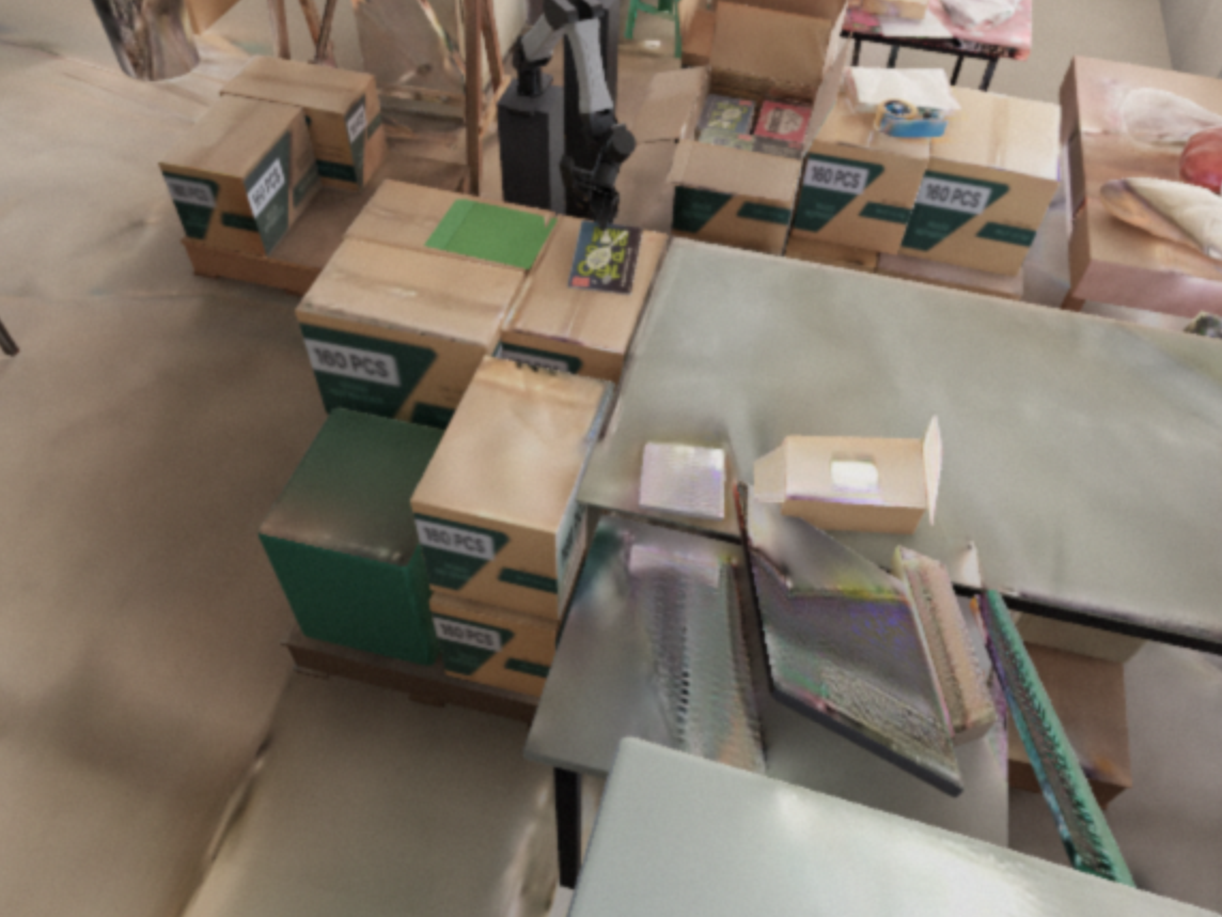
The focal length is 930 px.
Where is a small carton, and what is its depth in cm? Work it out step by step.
Location: (879, 482)
Edge pixels: (759, 502), (939, 468)
Span in pixels = √((939 − 759)² + (502 − 468)²) = 183 px
Real span ≈ 34.8 cm
Depth = focal length × real span ÷ span in pixels = 930 × 34.8 ÷ 183 = 176.9 cm
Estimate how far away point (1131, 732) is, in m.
2.368
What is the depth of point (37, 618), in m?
2.408
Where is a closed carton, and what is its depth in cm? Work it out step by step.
Location: (988, 154)
Edge pixels: (964, 266), (1013, 96)
Span in pixels = √((1013 − 964)² + (266 − 96)²) = 177 px
Real span ≈ 51.5 cm
Depth = focal length × real span ÷ span in pixels = 930 × 51.5 ÷ 177 = 270.6 cm
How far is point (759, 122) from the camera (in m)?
2.741
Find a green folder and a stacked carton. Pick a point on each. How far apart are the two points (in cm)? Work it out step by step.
Green folder: pixel (494, 234), depth ≈ 218.9 cm
Stacked carton: pixel (526, 456), depth ≈ 180.4 cm
Gap in the image plane ≈ 59.3 cm
Depth gap = 218.9 − 180.4 = 38.5 cm
Total distance = √(gap in the image plane² + depth gap²) = √(59.3² + 38.5²) = 70.7 cm
